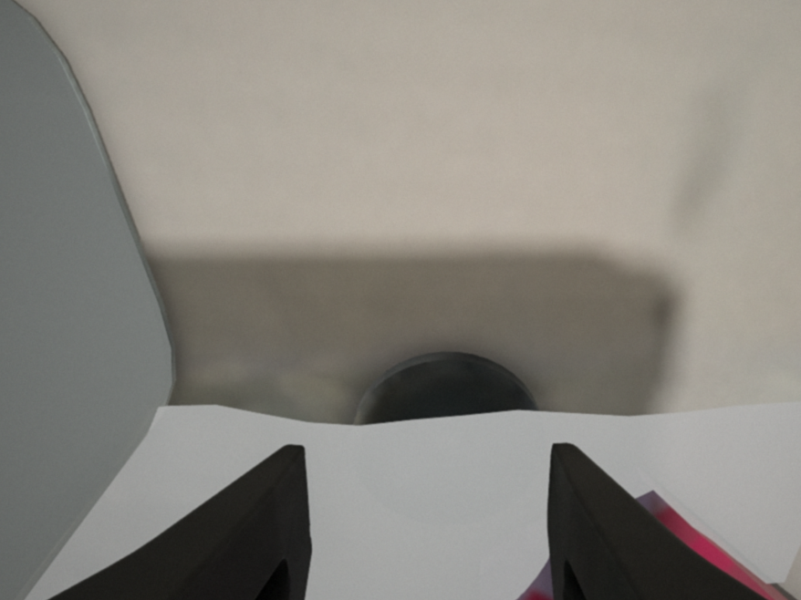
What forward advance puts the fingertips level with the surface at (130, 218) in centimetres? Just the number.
0.6
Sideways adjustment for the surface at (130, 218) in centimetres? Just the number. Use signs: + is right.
-3.7
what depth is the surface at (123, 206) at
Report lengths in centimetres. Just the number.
8.6
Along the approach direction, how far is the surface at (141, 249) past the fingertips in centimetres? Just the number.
0.5
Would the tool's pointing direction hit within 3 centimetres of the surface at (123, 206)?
No
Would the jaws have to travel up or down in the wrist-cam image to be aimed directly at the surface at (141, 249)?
up
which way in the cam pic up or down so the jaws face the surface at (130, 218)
up
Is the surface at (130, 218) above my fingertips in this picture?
Yes
